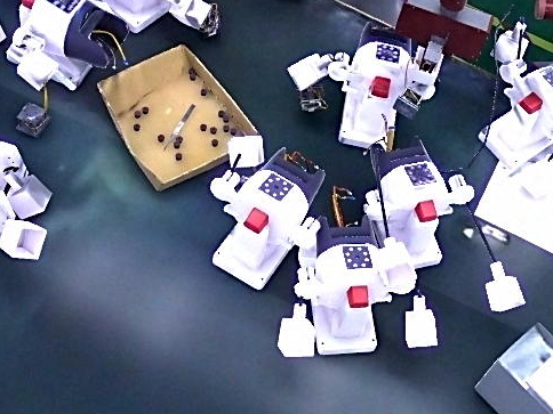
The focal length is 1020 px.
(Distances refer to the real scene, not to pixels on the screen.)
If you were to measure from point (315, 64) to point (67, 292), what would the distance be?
636 millimetres

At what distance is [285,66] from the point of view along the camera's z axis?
7.071 ft

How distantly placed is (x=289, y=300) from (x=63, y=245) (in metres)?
0.418

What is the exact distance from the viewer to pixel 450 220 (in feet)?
6.606

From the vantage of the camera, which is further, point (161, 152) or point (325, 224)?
point (161, 152)

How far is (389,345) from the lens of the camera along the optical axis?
186.2 cm

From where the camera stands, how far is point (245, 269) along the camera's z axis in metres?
1.884

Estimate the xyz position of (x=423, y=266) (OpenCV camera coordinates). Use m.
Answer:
(0.282, 0.114, 1.949)

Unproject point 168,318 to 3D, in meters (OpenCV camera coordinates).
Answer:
(-0.190, 0.199, 1.840)

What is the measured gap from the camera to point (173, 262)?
1897 millimetres

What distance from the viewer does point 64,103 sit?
204.3 cm

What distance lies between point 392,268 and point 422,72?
0.409 m

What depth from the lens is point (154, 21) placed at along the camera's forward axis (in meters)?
2.173

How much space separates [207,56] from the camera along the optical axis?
7.033 feet

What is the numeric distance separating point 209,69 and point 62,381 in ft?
2.363

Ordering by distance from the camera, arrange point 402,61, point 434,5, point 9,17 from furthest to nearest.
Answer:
point 9,17 → point 402,61 → point 434,5

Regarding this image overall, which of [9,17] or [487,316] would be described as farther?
[9,17]
